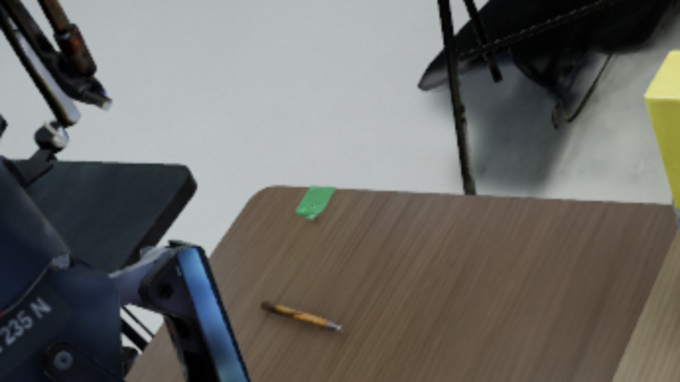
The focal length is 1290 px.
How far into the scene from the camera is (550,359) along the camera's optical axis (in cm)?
77.1

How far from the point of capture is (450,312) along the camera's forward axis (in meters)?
0.830

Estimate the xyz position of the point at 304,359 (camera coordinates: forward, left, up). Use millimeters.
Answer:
(845, 23, -110)

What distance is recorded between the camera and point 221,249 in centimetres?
96.8

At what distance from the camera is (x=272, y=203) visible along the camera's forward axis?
98.8 centimetres

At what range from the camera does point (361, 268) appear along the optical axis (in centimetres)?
89.3

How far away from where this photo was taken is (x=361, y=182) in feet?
7.139

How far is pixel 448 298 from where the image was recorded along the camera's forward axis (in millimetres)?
841

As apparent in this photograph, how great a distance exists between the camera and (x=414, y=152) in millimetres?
2185

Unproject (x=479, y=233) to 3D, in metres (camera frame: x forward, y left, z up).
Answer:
(0.877, -0.092, -0.028)

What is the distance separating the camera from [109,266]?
0.996 meters

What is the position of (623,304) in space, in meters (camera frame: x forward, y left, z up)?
(0.784, -0.164, -0.066)
